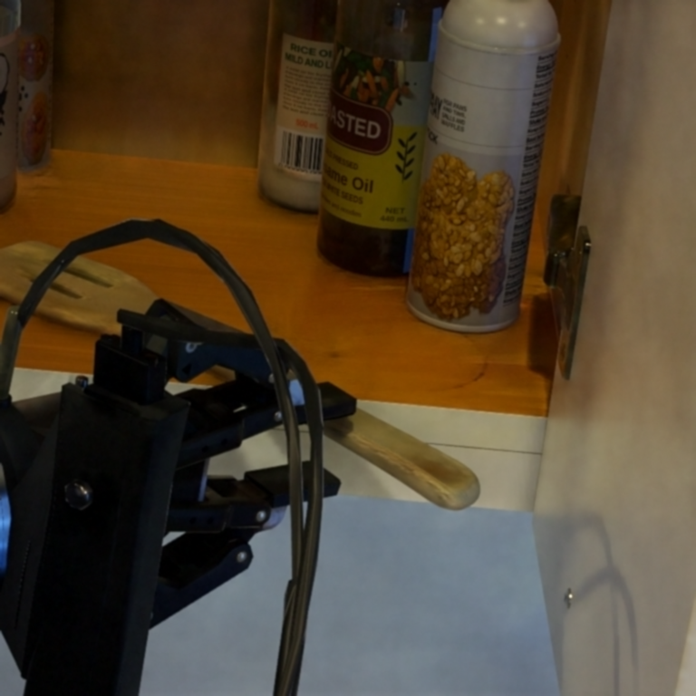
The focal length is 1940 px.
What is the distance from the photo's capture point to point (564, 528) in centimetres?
79.3

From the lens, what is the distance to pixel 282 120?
1.033 metres

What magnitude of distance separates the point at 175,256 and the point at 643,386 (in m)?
0.393

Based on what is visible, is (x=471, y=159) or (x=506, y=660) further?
(x=506, y=660)

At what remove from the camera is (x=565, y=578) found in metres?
0.779

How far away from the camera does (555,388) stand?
844 mm

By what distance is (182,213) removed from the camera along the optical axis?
1.041 metres

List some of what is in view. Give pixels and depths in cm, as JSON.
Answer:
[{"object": "wooden spatula", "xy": [362, 431], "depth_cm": 82.3}]

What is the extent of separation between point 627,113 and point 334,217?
283 millimetres

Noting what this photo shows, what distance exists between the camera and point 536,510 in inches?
34.37

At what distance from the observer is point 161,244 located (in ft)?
3.287

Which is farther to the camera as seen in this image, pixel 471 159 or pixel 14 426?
pixel 471 159

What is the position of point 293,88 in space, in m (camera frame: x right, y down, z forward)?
(-0.029, -0.137, 1.021)

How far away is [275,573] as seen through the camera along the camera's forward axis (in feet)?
4.158

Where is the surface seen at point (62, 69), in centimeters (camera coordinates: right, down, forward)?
(-16.0, -15.6, 108.6)

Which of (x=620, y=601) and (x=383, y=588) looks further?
(x=383, y=588)

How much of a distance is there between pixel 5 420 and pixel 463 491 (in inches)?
7.93

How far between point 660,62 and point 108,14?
0.479 metres
